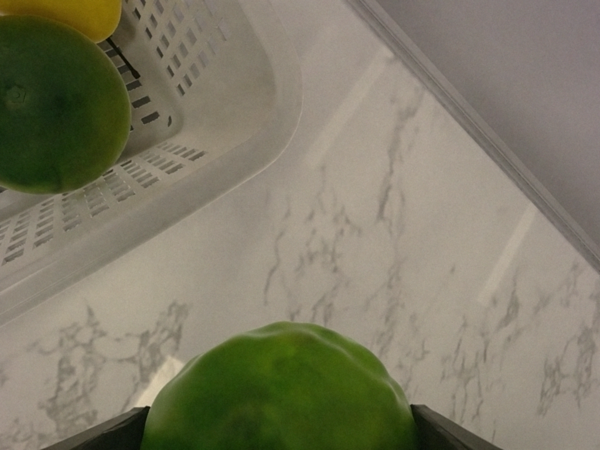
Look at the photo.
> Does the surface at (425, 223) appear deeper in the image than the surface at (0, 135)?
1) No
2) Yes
2) Yes
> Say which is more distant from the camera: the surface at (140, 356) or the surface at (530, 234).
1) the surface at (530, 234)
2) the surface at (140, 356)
1) the surface at (530, 234)
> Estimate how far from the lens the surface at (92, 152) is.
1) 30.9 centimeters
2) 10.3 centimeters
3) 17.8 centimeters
3) 17.8 centimeters
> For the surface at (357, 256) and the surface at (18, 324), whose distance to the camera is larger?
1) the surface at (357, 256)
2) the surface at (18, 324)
1) the surface at (357, 256)
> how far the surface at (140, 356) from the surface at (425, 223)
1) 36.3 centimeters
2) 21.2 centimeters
2) 21.2 centimeters
